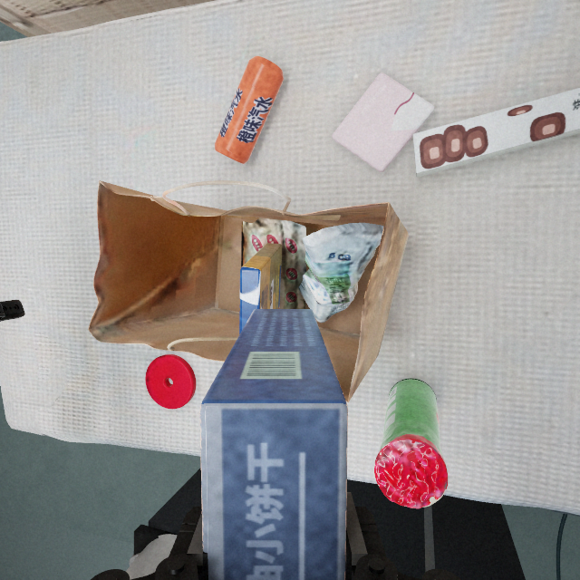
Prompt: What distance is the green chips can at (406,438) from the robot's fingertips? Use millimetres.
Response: Approximately 280 millimetres.

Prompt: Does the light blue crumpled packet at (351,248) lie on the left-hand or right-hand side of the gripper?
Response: right

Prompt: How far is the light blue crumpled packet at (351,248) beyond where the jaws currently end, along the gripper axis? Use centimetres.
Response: Looks like 32.7 centimetres.

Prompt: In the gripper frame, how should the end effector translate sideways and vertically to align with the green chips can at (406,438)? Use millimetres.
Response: It's 118 millimetres to the right and 77 millimetres down in the gripper's frame.

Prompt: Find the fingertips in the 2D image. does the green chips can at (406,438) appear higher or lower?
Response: The green chips can at (406,438) is higher in the 2D image.

